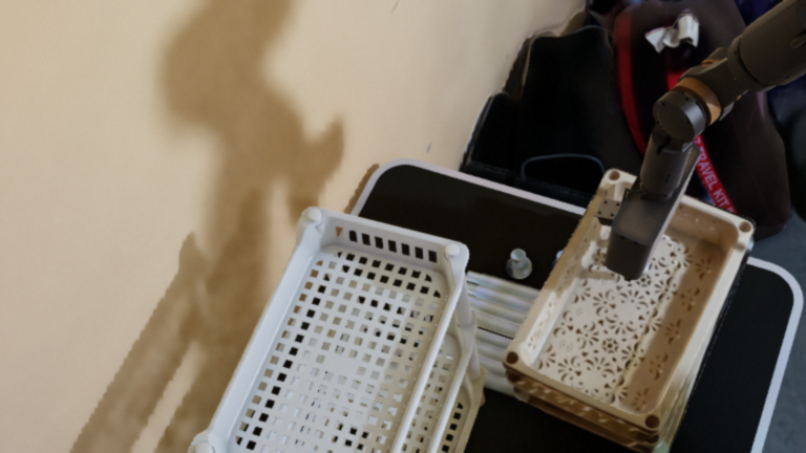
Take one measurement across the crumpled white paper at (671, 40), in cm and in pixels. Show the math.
True size: about 9.1 cm
Edge pixels: (656, 50), (699, 24)
Apparent size = sqrt((699 - 656)^2 + (50 - 24)^2) = 50 px
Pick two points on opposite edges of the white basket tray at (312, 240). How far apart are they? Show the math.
True size: about 17.5 cm
Edge pixels: (258, 322), (425, 385)
Apparent size = sqrt((425 - 258)^2 + (385 - 322)^2) = 178 px
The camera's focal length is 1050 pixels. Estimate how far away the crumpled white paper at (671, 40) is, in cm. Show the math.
Distance from the camera = focal length * true size / apparent size = 1050 * 9.1 / 50 = 191.1 cm
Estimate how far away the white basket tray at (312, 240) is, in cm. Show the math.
Distance from the camera = focal length * true size / apparent size = 1050 * 17.5 / 178 = 103.2 cm
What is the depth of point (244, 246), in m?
1.23
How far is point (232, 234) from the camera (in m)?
1.20
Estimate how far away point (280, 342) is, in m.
1.00
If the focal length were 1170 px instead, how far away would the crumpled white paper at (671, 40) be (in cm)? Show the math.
Distance from the camera = focal length * true size / apparent size = 1170 * 9.1 / 50 = 212.9 cm
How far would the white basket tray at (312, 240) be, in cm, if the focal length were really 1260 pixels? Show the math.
Distance from the camera = focal length * true size / apparent size = 1260 * 17.5 / 178 = 123.9 cm
